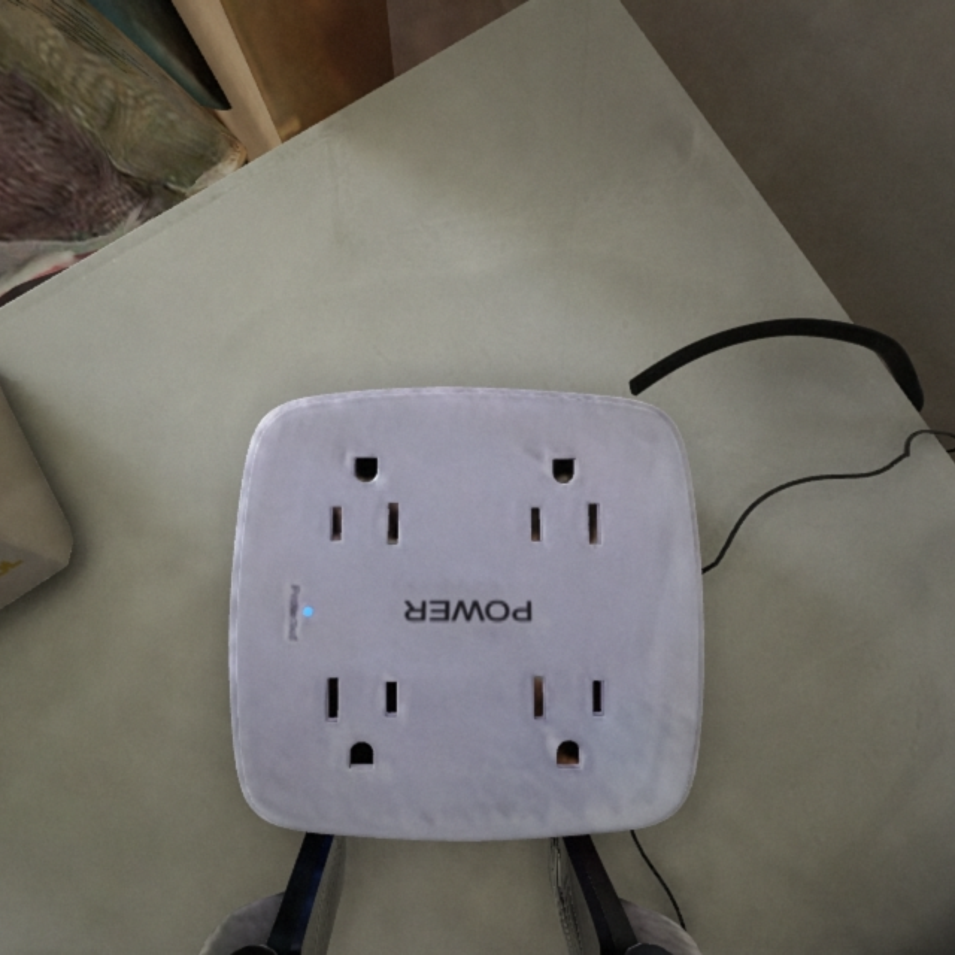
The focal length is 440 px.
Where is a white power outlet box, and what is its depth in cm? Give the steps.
Pixel: (482, 687)
Edges: (229, 614), (702, 614)
Apparent size = 702 − 229 = 473 px
Real size ≈ 10.4 cm
Distance from the camera = focal length × real size / apparent size = 440 × 10.4 / 473 = 9.7 cm
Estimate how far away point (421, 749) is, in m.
0.096
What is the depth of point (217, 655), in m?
0.136
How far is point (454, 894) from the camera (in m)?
0.131
